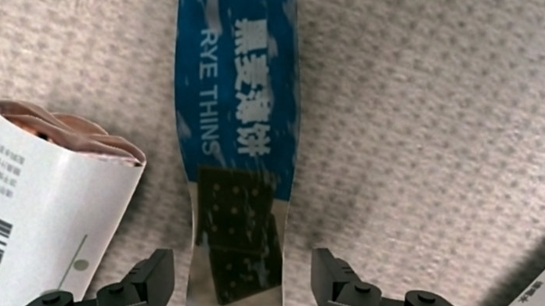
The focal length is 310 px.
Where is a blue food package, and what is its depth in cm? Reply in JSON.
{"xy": [213, 91], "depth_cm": 11.6}
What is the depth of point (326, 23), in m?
0.152
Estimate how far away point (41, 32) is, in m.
0.154
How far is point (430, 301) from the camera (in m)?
0.095
